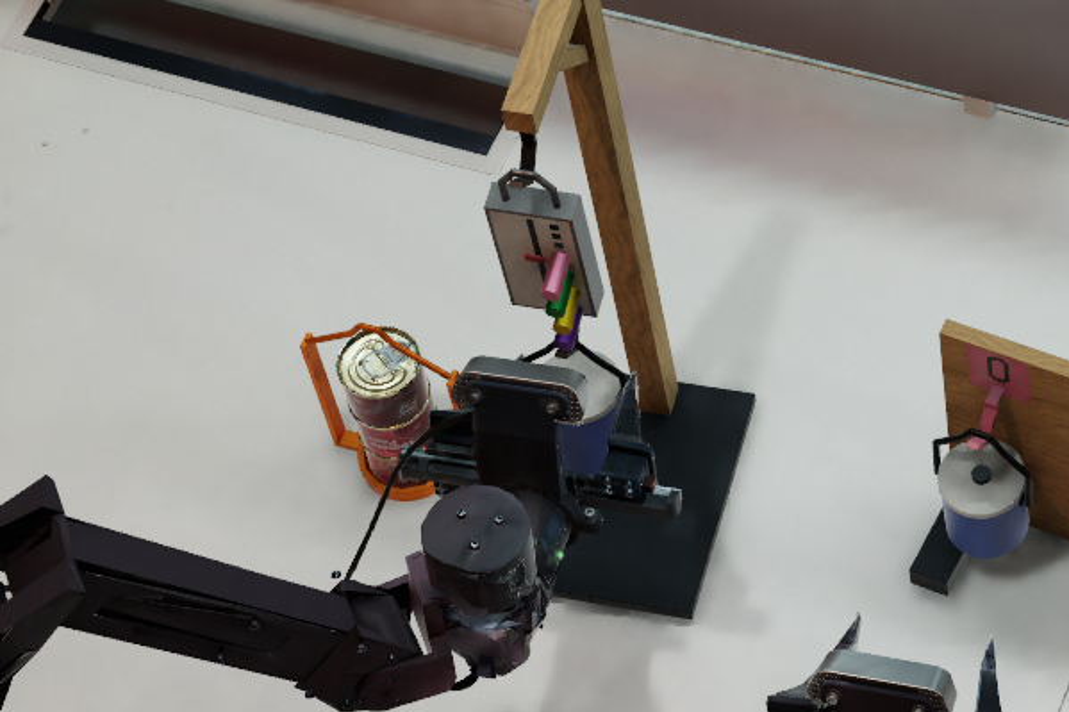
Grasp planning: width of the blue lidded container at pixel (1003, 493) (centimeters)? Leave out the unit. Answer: 6
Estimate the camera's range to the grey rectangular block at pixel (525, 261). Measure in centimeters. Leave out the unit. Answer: 201
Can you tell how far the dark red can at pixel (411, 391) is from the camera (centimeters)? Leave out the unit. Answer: 224
